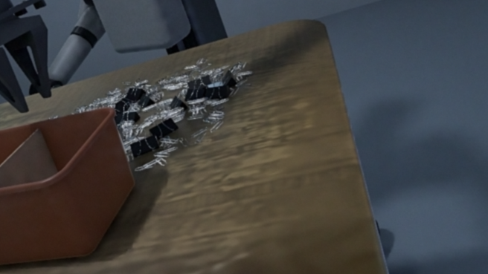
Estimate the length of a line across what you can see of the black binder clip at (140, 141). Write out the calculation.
True size ≈ 3.2 cm
Edges: (130, 146), (155, 135)
Size in the image = √((155 - 130)² + (146 - 135)²) = 27 px
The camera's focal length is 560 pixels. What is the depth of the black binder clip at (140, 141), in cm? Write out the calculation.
Distance from the camera = focal length × true size / size in the image = 560 × 3.2 / 27 = 66.4 cm
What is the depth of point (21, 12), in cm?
60.5
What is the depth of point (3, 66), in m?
0.538
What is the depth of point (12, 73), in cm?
54.8
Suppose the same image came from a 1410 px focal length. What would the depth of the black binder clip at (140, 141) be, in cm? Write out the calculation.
Distance from the camera = focal length × true size / size in the image = 1410 × 3.2 / 27 = 167.1 cm
